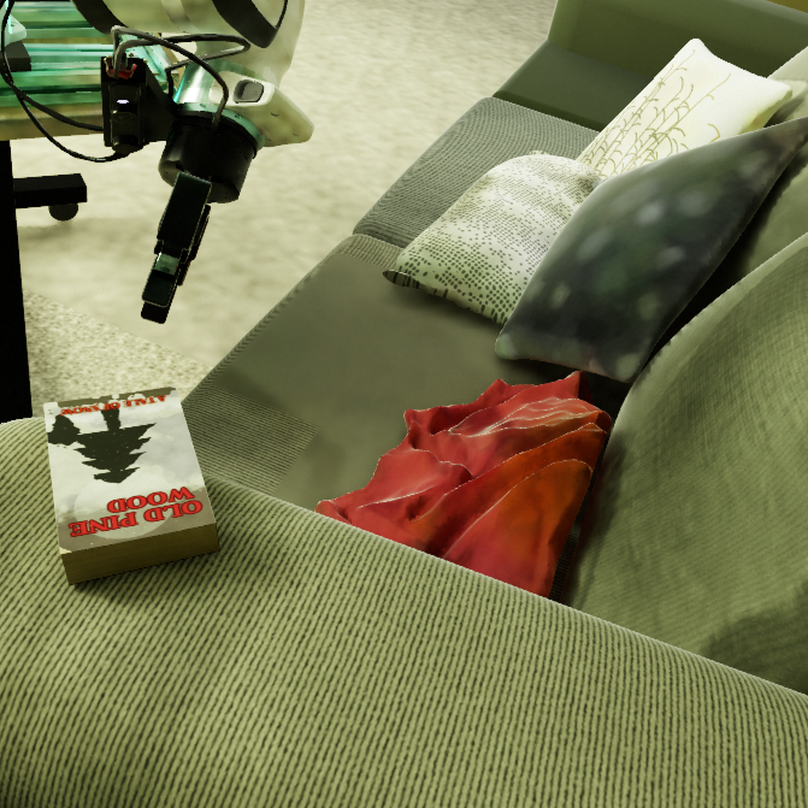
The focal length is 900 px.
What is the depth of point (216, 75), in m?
0.67
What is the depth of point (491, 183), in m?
1.72
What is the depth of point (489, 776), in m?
0.57
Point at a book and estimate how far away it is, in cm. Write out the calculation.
Position in the image: (140, 512)
Endpoints: (53, 495), (197, 462)
Apparent span = √((197 − 53)² + (495 − 462)²) = 148 px
True span ≈ 10.5 cm
Distance = focal length × true span / apparent span = 900 × 10.5 / 148 = 63.9 cm
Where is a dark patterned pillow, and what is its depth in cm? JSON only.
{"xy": [607, 314], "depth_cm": 121.2}
